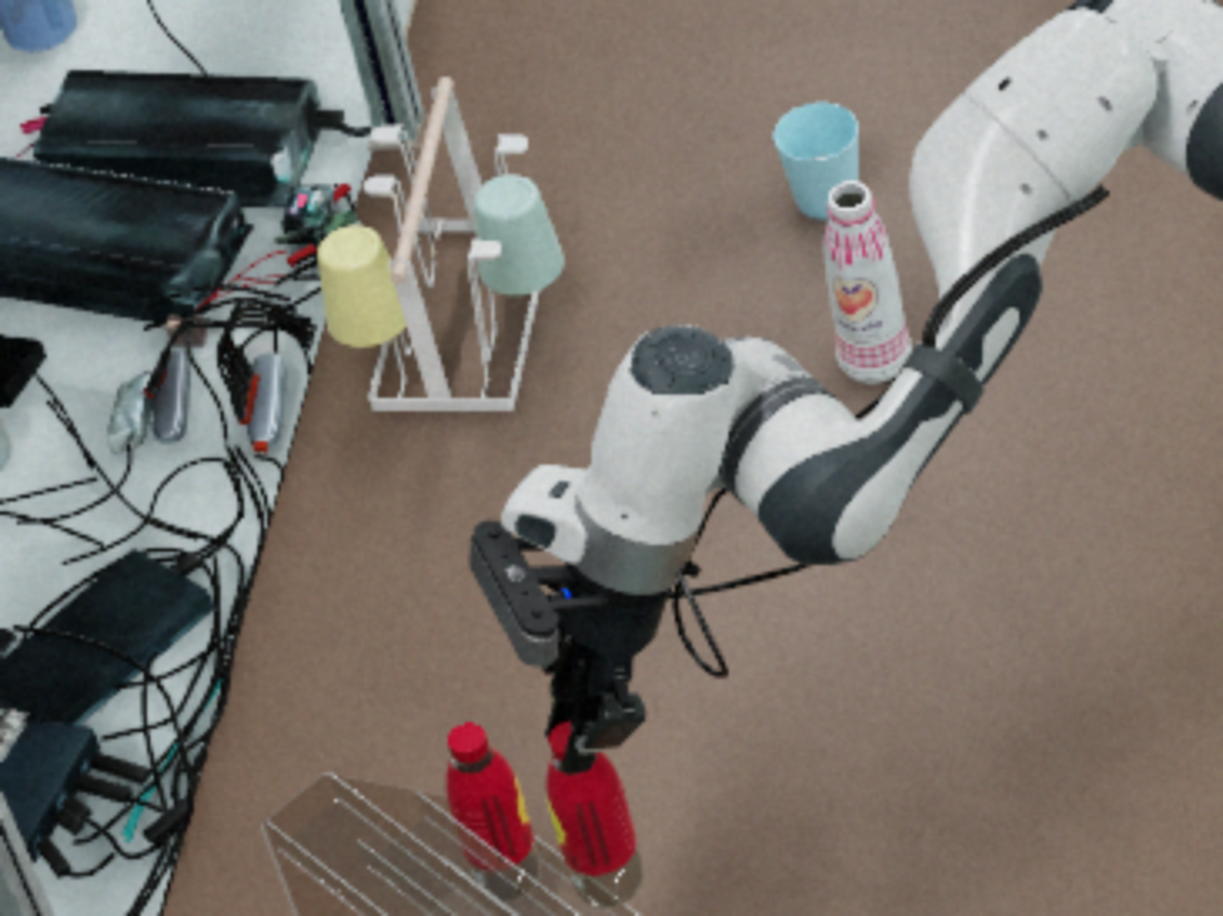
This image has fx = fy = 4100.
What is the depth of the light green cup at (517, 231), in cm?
361.8
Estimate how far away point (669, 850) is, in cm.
331.6
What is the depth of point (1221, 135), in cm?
281.2
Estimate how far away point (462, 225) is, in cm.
378.3
